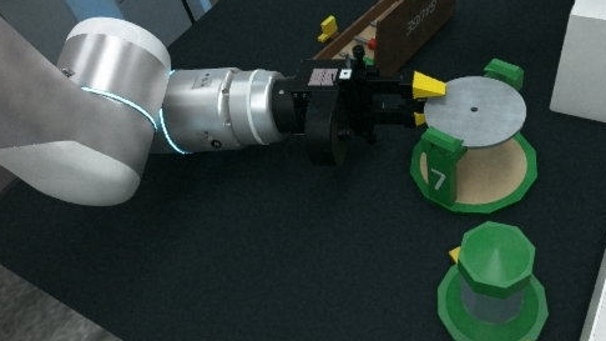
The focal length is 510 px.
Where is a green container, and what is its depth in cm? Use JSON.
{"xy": [503, 295], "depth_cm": 43.0}
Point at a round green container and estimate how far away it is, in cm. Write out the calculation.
Position in the image: (471, 195)
Opposite edges: (410, 168), (537, 177)
Size in pixels = √((537 − 410)² + (177 − 168)²) = 127 px
True size ≈ 15.0 cm
Depth = focal length × true size ÷ size in pixels = 510 × 15.0 ÷ 127 = 60.2 cm
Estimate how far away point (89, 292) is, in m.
0.579
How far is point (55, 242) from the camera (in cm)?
63.1
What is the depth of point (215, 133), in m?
0.586
